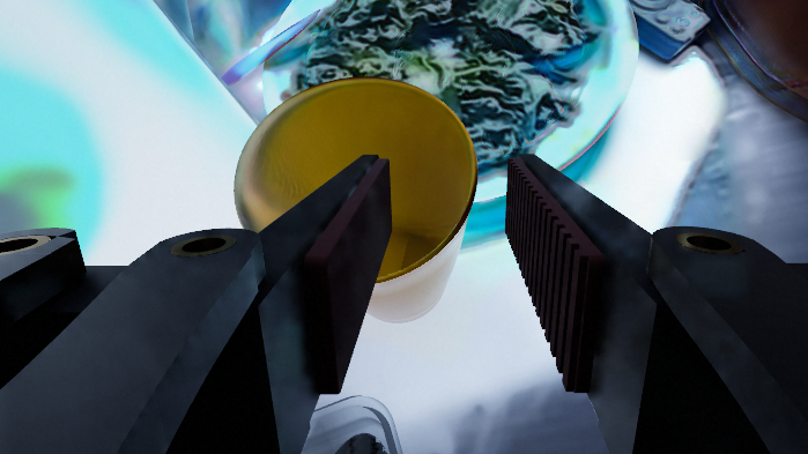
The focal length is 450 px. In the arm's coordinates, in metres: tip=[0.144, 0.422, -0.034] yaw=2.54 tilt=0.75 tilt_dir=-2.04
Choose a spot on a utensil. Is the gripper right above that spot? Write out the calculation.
Utensil: pixel (289, 34)
Spot straight below the gripper: (457, 232)
Gap right in the picture ≈ -0.119 m
Gap up in the picture ≈ 0.183 m
Picture right, in the arm's axes = (cos(yaw), sin(yaw)) = (cos(2.54), sin(2.54)) = (-0.824, 0.566)
Picture up, in the arm's axes = (-sin(yaw), cos(yaw)) = (-0.566, -0.824)
Move = gap right * picture right + gap up * picture up = -0.119 * (-0.824, 0.566) + 0.183 * (-0.566, -0.824) = (-0.006, -0.218) m
Goal = tip + move = (0.144, 0.422) + (-0.006, -0.218) = (0.138, 0.204) m
Distance to move = sqrt((-0.006)^2 + (-0.218)^2) = 0.218 m
Lined up (within 0.02 m)? 0.218 >= 0.02, so no
